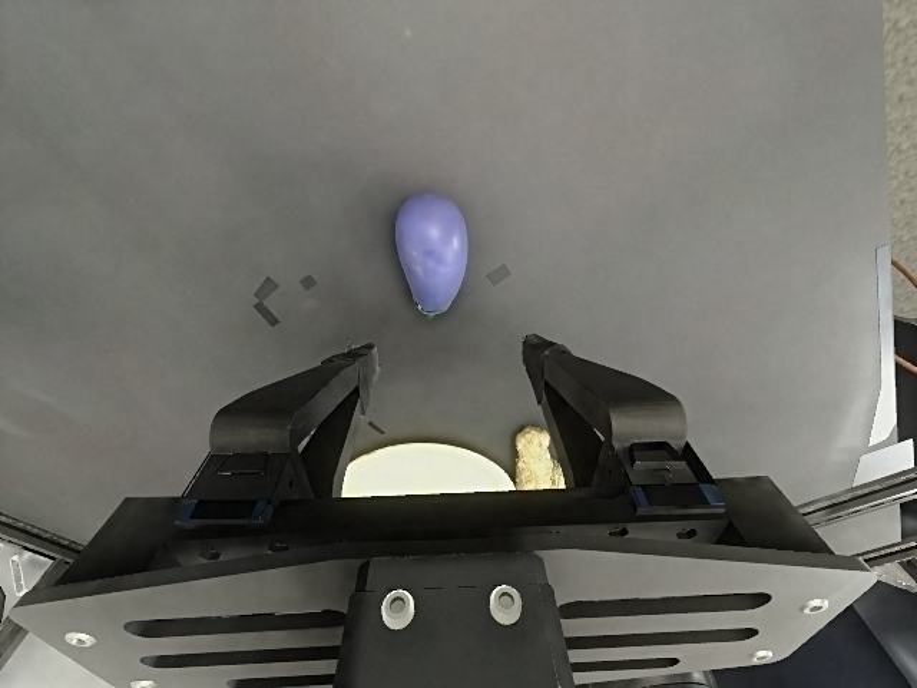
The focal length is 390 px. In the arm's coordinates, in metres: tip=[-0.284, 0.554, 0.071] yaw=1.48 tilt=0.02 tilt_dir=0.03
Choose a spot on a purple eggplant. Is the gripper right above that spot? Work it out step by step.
Purple eggplant: at (420, 244)
Where the gripper would land: (448, 285)
Gap right in the image ≈ -0.012 m
Gap up in the image ≈ 0.027 m
Image right, in the arm's axes = (cos(yaw), sin(yaw)) = (cos(1.48), sin(1.48)) = (0.091, 0.996)
Image up, in the arm's axes = (-sin(yaw), cos(yaw)) = (-0.996, 0.091)
Move = gap right × image right + gap up × image up = -0.012 × (0.091, 0.996) + 0.027 × (-0.996, 0.091) = (-0.028, -0.009) m
Goal = tip + move = (-0.284, 0.554) + (-0.028, -0.009) = (-0.312, 0.545) m
Length of the move = √((-0.028)² + (-0.009)²) = 0.029 m
Lined up (within 0.02 m)? 0.029 ≥ 0.02, so no
